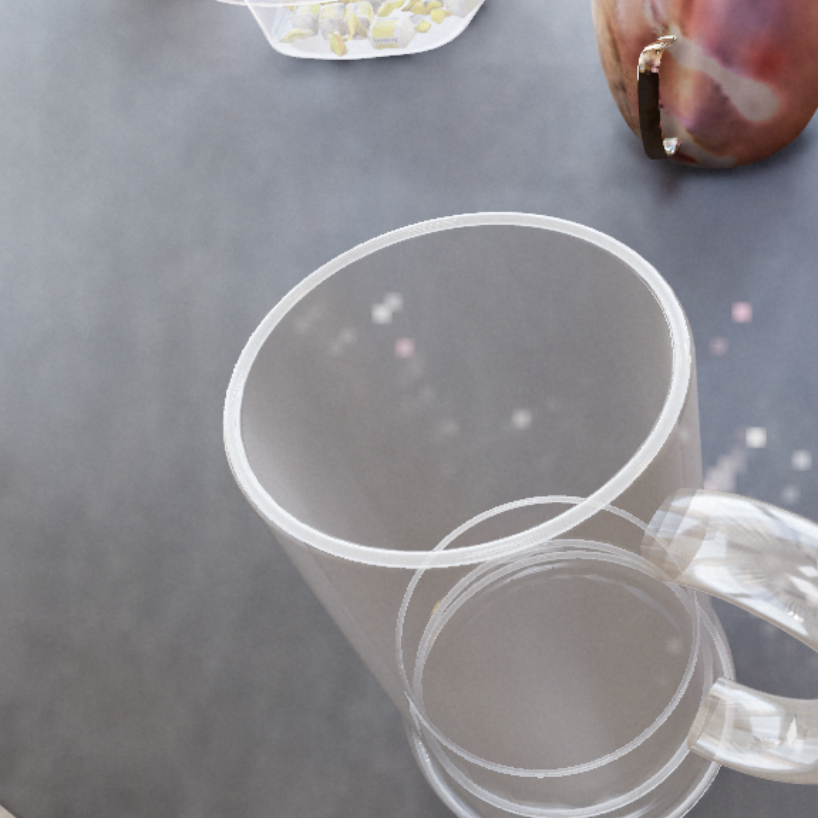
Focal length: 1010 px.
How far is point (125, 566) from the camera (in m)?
0.37
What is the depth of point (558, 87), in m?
0.50
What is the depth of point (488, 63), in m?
0.52
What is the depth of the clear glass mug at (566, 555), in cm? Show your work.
Real size ≈ 15.4 cm
Opposite edges: (325, 263), (745, 773)
Size in the image = √((745 − 325)² + (773 − 263)²) = 661 px
Depth = focal length × real size / size in the image = 1010 × 15.4 / 661 = 23.5 cm
